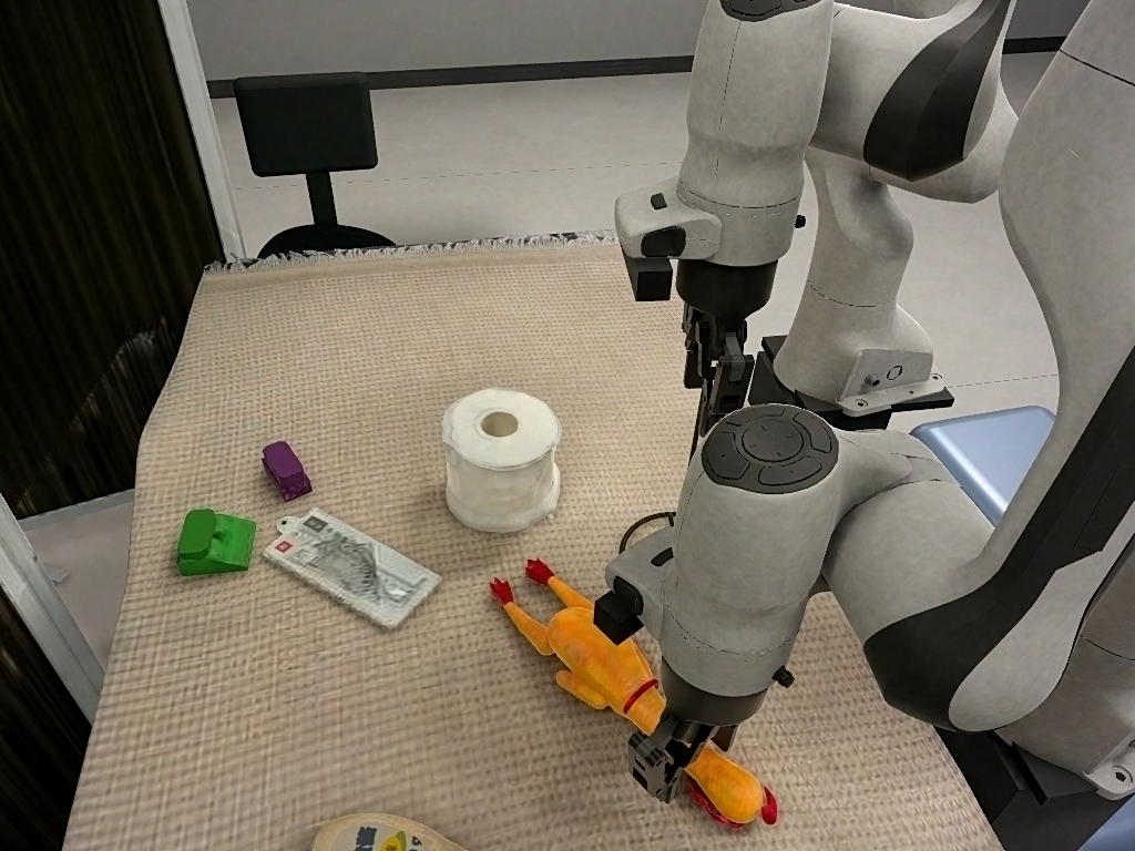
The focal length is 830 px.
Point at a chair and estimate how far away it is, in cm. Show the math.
Pixel: (277, 124)
Opposite edges: (252, 170), (376, 153)
Size in the image = √((376 - 252)² + (170 - 153)²) = 125 px
True size ≈ 25.6 cm
Distance from the camera = focal length · true size / size in the image = 830 · 25.6 / 125 = 170.0 cm
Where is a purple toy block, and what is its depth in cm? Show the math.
Pixel: (290, 482)
Opposite edges: (272, 444), (298, 497)
Size in the image = √((298 - 272)² + (497 - 444)²) = 59 px
True size ≈ 7.0 cm
Distance from the camera = focal length · true size / size in the image = 830 · 7.0 / 59 = 98.5 cm
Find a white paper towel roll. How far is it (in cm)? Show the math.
Pixel: (524, 477)
Opposite edges: (502, 387), (502, 532)
Size in the image = 532 - 387 = 145 px
True size ≈ 16.2 cm
Distance from the camera = focal length · true size / size in the image = 830 · 16.2 / 145 = 92.7 cm
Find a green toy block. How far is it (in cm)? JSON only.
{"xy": [213, 536], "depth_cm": 84.9}
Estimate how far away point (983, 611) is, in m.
0.39
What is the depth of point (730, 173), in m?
0.55
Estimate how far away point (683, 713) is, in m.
0.56
